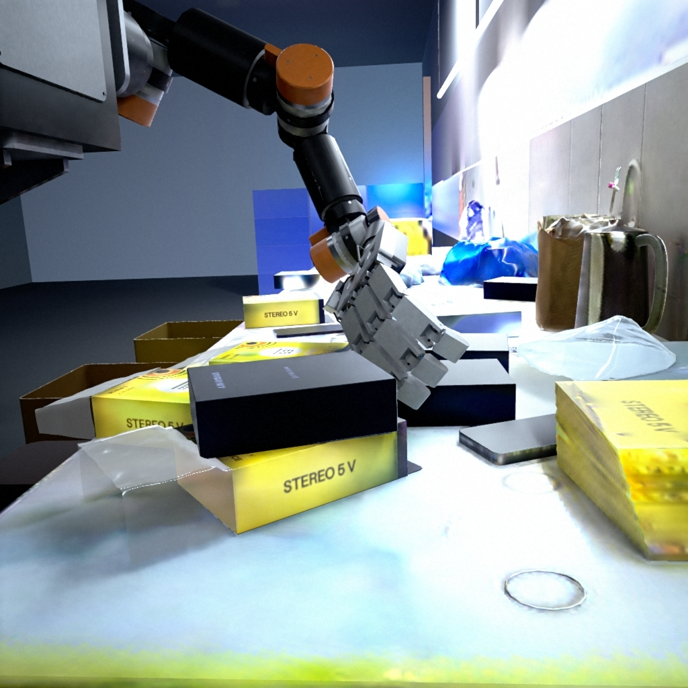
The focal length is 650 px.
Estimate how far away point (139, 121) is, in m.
1.09
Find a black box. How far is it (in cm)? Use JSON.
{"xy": [526, 289], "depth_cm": 164.2}
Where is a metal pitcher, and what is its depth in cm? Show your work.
Location: (603, 278)
Edge pixels: (580, 272), (667, 280)
Apparent size = sqrt((667 - 580)^2 + (280 - 272)^2) = 87 px
Physical size ≈ 13.8 cm
Distance = focal length * physical size / apparent size = 650 * 13.8 / 87 = 103.1 cm
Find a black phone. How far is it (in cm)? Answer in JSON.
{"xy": [518, 433], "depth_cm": 67.9}
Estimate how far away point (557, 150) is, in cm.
186.3
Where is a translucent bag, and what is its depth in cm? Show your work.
Location: (596, 343)
Edge pixels: (528, 364), (657, 340)
Apparent size = sqrt((657 - 528)^2 + (364 - 340)^2) = 131 px
Physical size ≈ 16.4 cm
Distance = focal length * physical size / apparent size = 650 * 16.4 / 131 = 81.4 cm
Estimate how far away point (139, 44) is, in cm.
95.8
